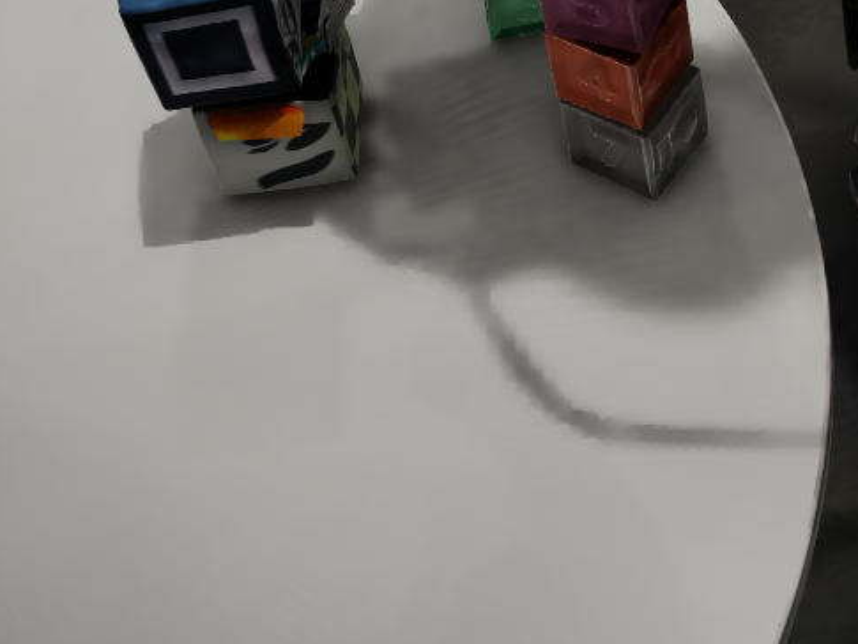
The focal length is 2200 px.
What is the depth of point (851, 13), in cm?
139.5
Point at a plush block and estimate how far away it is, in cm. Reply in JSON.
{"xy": [229, 43], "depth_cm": 110.1}
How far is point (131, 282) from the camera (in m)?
1.176
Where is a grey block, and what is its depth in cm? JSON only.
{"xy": [683, 105], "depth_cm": 114.2}
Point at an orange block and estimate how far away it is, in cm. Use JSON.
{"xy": [614, 71], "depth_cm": 109.0}
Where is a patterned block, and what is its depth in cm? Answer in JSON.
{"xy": [328, 138], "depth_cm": 115.8}
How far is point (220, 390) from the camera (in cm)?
112.2
